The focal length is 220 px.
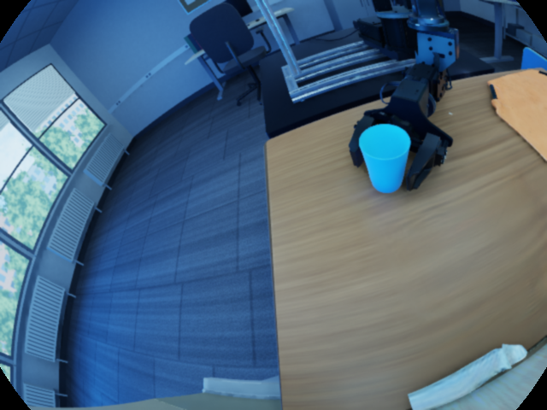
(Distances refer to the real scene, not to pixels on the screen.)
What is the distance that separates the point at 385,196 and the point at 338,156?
7.7 cm

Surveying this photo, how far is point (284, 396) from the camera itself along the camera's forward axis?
0.126 m

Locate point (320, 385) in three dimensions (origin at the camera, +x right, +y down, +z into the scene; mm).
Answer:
(35, 136, 123)

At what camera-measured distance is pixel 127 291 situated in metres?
1.440

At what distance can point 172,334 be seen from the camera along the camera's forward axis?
3.484ft

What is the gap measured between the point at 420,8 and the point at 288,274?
30.6 centimetres

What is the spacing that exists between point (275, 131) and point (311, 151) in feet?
0.424

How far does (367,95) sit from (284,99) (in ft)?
0.572

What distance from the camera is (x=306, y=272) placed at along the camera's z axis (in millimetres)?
182

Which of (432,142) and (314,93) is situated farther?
(314,93)

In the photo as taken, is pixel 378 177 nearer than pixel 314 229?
Yes

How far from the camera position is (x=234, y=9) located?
129.1cm

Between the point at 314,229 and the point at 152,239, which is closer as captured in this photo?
the point at 314,229

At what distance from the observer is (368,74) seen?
0.338 metres

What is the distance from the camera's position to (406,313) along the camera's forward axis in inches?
5.02

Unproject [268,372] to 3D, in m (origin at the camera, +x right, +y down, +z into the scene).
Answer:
(-0.021, 0.736, 0.764)

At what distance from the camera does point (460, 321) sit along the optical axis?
0.102 metres
